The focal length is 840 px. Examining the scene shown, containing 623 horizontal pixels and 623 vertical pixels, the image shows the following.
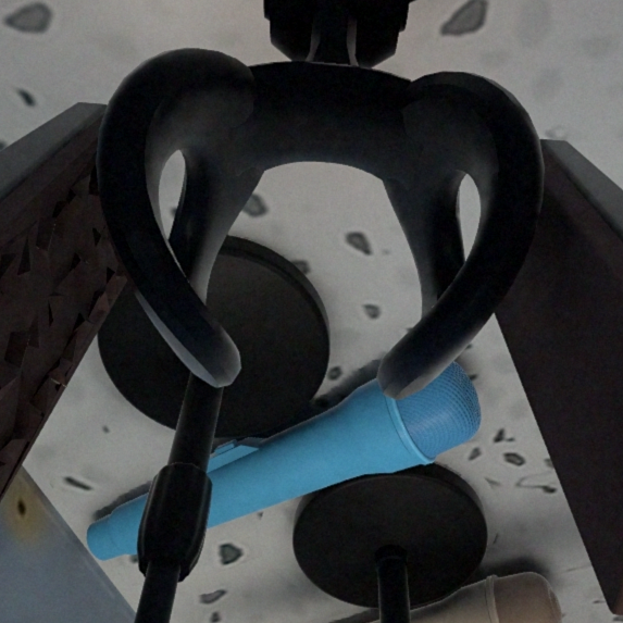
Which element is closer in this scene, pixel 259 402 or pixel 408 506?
pixel 259 402

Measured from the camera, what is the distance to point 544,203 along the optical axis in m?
0.081

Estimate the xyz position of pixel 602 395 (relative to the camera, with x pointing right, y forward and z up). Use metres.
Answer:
(0.021, 0.061, -0.006)

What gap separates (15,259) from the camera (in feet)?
0.202

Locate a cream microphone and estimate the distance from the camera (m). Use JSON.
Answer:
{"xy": [535, 618], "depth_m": 0.465}

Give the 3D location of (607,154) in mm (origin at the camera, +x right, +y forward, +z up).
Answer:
(131, 369, 69)

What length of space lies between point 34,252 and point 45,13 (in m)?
0.314

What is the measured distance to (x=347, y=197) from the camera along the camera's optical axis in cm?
38.4

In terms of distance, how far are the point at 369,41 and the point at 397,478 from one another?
1.224 feet

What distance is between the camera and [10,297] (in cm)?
6.3

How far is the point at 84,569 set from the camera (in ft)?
1.656

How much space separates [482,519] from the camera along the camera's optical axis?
1.529 ft

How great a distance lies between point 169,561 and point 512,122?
25.5 cm

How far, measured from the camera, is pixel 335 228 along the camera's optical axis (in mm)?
392

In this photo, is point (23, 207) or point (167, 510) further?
point (167, 510)

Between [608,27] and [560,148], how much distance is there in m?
0.283

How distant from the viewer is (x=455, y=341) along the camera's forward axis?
0.071m

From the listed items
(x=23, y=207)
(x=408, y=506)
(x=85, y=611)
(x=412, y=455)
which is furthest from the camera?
(x=85, y=611)
